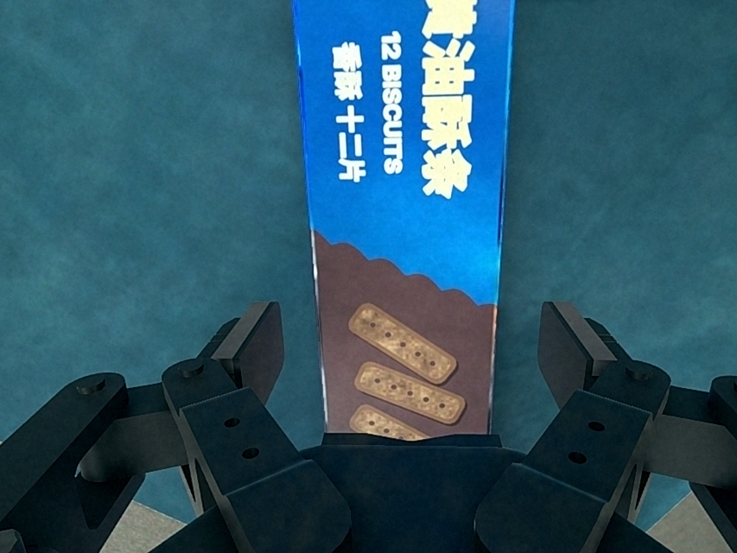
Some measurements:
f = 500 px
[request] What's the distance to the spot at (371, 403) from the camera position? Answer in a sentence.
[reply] Judging by eye, the spot at (371, 403) is 15.8 centimetres from the camera.
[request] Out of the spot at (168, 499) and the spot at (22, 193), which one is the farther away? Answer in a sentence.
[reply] Out of the spot at (168, 499) and the spot at (22, 193), the one further from the camera is the spot at (168, 499).
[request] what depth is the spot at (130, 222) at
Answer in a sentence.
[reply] The camera sees the spot at (130, 222) at a depth of 19.3 centimetres.
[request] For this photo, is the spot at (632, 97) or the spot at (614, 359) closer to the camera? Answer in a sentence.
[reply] Between the spot at (614, 359) and the spot at (632, 97), the nearer to the camera turns out to be the spot at (614, 359).
